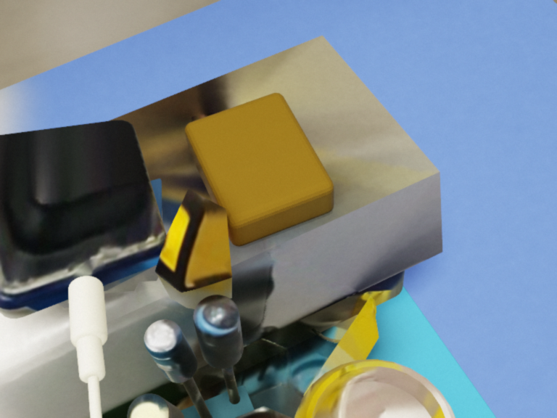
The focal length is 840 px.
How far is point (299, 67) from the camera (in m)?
0.509
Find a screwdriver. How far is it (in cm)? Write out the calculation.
Location: (167, 337)
Edge pixels: (167, 378), (197, 362)
Size in the image = √((197 − 167)² + (378 − 362)²) = 34 px
Real size ≈ 1.6 cm
Depth = focal length × real size / size in the image = 840 × 1.6 / 34 = 39.5 cm
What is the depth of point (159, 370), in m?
0.456
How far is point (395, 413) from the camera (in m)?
0.451
